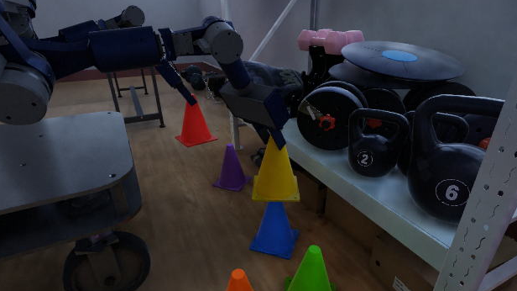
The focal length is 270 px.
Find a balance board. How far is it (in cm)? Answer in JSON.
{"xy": [425, 68], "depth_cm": 76.4}
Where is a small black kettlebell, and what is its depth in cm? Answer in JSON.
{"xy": [379, 150], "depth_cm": 66.2}
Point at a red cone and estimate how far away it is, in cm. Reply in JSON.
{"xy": [195, 133], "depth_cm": 102.1}
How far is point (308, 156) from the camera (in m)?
0.82
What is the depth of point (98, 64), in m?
0.40
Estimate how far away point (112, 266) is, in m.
0.59
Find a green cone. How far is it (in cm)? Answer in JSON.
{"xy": [312, 283], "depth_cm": 58.9}
